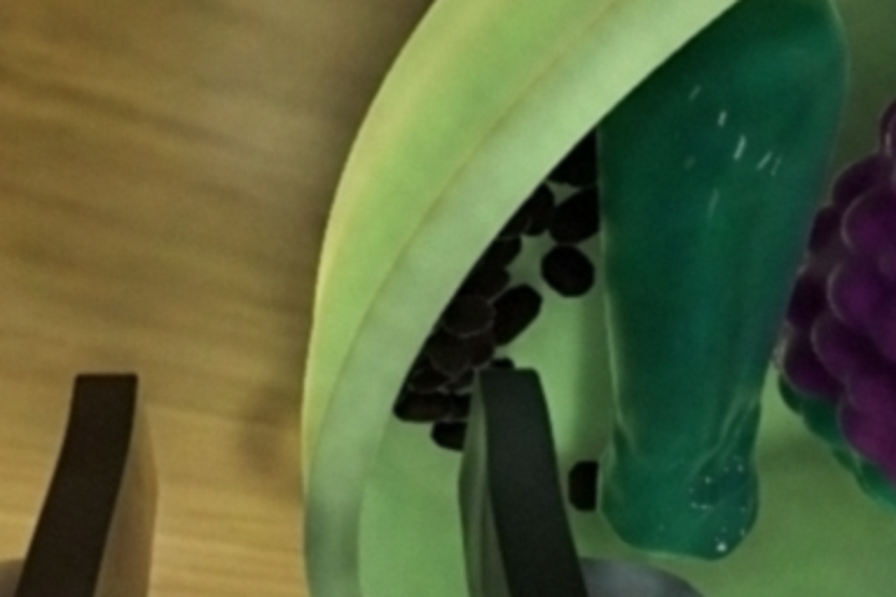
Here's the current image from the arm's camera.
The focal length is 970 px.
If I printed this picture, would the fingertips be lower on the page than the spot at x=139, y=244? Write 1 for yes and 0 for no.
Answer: 1
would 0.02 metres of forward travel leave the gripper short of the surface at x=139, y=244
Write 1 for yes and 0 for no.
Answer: 1
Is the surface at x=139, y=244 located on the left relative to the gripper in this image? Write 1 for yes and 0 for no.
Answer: 1
